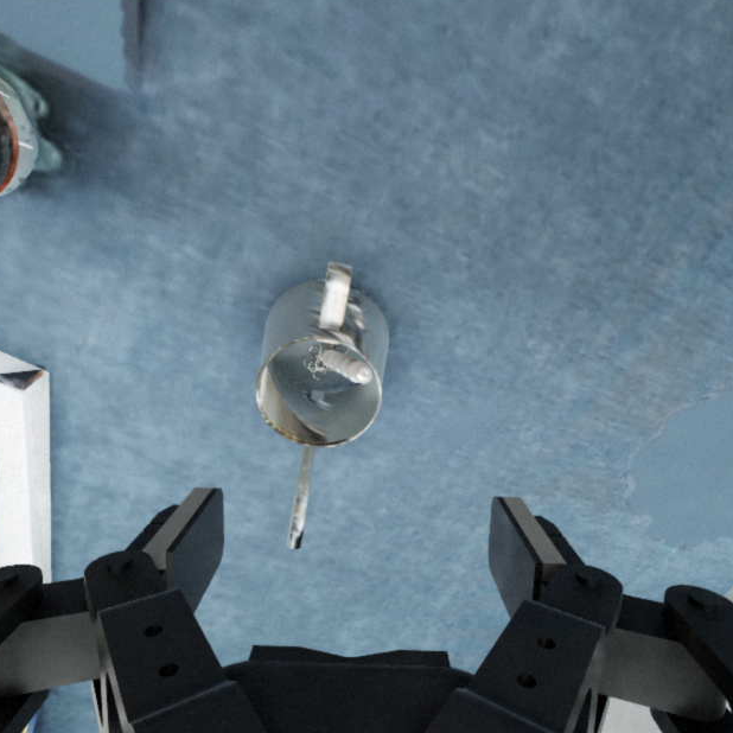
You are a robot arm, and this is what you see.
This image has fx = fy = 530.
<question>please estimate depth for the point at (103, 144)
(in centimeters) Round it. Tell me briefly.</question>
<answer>Measured from the camera, the point at (103, 144) is 28 centimeters away.</answer>
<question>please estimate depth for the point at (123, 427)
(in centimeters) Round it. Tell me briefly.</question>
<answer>Measured from the camera, the point at (123, 427) is 36 centimeters away.</answer>
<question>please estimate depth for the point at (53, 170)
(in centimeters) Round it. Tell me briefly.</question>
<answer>Measured from the camera, the point at (53, 170) is 29 centimeters away.</answer>
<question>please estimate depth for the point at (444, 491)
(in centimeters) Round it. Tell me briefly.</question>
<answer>Measured from the camera, the point at (444, 491) is 39 centimeters away.</answer>
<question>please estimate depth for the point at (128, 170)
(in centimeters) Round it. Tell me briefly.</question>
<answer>Measured from the camera, the point at (128, 170) is 29 centimeters away.</answer>
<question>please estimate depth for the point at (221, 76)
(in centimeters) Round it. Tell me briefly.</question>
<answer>Measured from the camera, the point at (221, 76) is 27 centimeters away.</answer>
